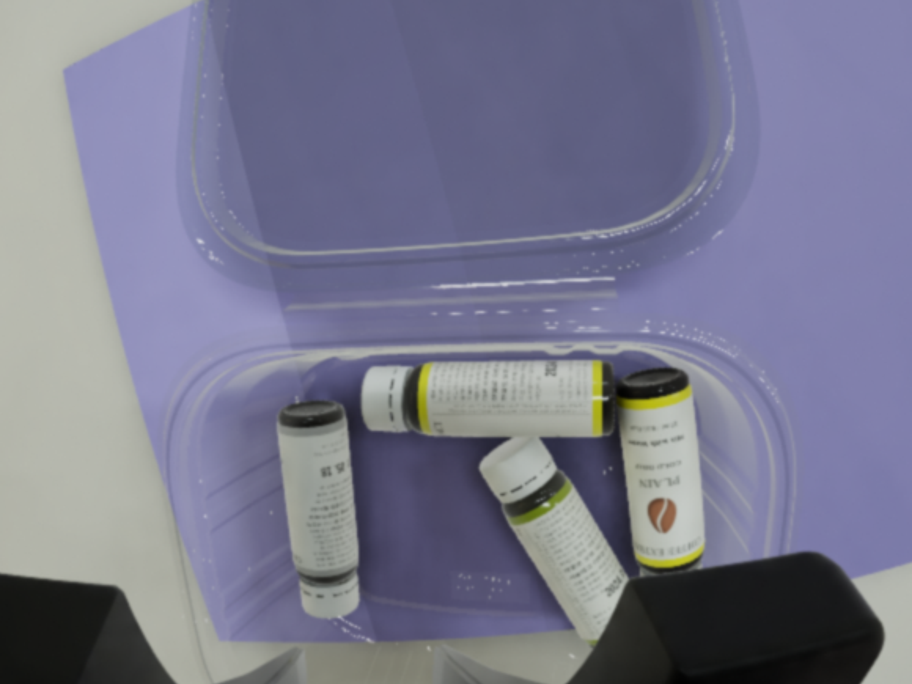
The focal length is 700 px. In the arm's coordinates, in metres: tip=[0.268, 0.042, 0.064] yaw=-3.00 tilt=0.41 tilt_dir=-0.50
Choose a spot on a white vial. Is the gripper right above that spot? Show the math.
White vial: at (313, 533)
Going straight down, the gripper lands at: (458, 497)
Error right in the image ~ -0.045 m
Error up in the image ~ -0.009 m
Image right, in the arm's axes = (cos(yaw), sin(yaw)) = (cos(-3.00), sin(-3.00)) = (-0.990, -0.141)
Image up, in the arm's axes = (-sin(yaw), cos(yaw)) = (0.141, -0.990)
Move = error right * image right + error up * image up = -0.045 * (-0.990, -0.141) + (-0.009) * (0.141, -0.990) = (0.043, 0.015) m
New position = tip + move = (0.268, 0.042) + (0.043, 0.015) = (0.311, 0.057) m
Distance to move = sqrt(0.043**2 + 0.015**2) = 0.046 m
Lined up (within 0.02 m)? 0.046 >= 0.02, so no
